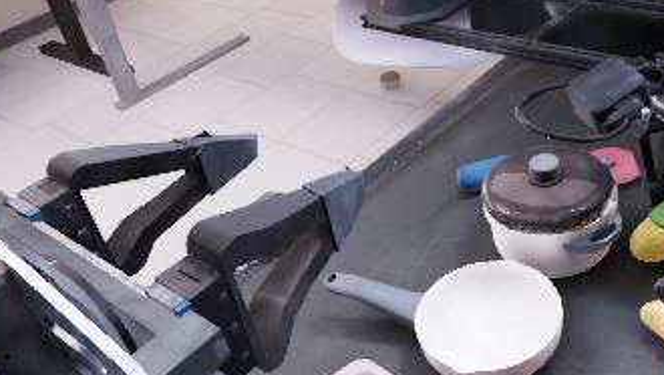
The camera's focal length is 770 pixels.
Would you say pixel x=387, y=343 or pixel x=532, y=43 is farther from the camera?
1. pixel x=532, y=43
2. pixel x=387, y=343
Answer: 1
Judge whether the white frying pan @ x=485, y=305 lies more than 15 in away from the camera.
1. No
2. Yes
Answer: 2
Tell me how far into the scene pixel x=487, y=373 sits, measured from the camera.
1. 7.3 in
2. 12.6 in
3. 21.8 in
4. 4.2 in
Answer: 3
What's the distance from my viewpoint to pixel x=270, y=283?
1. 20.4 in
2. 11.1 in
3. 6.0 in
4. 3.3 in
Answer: 2
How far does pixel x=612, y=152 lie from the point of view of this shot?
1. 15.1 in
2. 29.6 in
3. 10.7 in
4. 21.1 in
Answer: 2
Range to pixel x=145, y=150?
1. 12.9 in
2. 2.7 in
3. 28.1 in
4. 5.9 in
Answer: 1
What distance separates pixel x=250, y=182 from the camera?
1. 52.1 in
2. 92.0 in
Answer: 2
